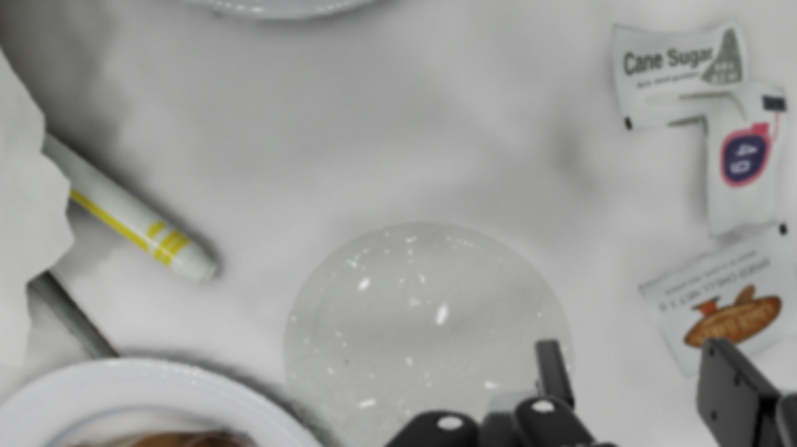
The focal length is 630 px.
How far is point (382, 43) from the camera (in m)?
0.237
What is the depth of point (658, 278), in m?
0.264
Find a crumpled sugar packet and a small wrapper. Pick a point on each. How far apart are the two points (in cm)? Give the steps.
Crumpled sugar packet: pixel (740, 140), depth: about 23.6 cm
Small wrapper: pixel (653, 87), depth: about 23.5 cm
Difference in the image plane: about 3.8 cm
Depth difference = 23.6 - 23.5 = 0.1 cm
Distance = sqrt(difference in the image plane^2 + depth difference^2) = sqrt(3.8^2 + 0.1^2) = 3.8 cm
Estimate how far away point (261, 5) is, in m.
0.223
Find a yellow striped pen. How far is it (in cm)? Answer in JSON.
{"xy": [87, 189], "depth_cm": 24.1}
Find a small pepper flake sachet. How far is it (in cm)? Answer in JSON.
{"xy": [751, 282], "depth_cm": 26.3}
